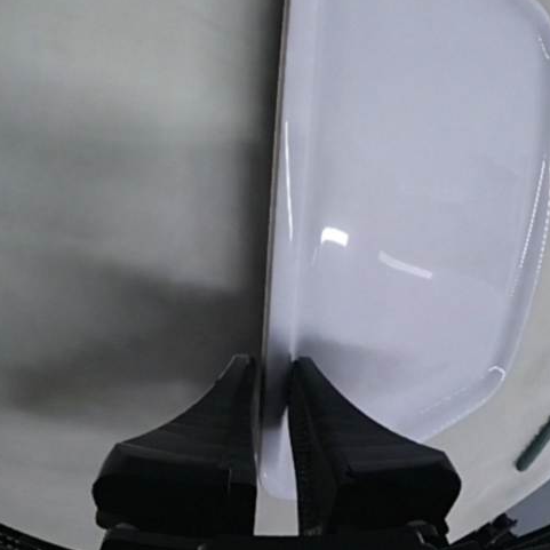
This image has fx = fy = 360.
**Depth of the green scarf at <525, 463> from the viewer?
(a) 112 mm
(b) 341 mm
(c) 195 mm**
(b)

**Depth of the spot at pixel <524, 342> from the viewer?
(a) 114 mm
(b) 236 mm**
(b)

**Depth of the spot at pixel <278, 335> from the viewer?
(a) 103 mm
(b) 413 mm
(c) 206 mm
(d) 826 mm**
(a)

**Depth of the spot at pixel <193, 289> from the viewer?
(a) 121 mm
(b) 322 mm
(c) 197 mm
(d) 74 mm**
(a)

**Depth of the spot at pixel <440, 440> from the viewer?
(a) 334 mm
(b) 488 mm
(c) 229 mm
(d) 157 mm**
(c)

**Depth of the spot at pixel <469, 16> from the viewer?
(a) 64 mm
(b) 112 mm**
(b)

